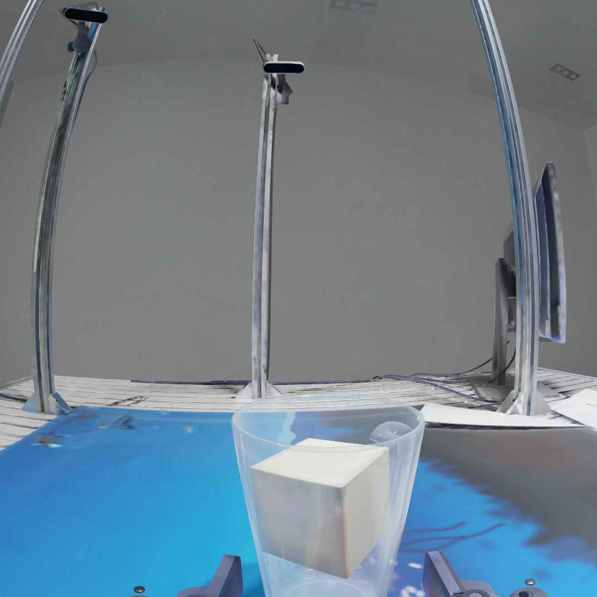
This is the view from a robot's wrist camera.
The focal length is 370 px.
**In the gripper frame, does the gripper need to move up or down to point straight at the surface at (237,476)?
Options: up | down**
down

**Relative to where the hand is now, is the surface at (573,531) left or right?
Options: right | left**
right

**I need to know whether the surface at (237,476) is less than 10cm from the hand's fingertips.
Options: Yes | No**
No

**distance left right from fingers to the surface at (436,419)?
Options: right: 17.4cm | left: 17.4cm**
right: 17.4cm

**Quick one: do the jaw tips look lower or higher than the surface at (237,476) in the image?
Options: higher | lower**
lower

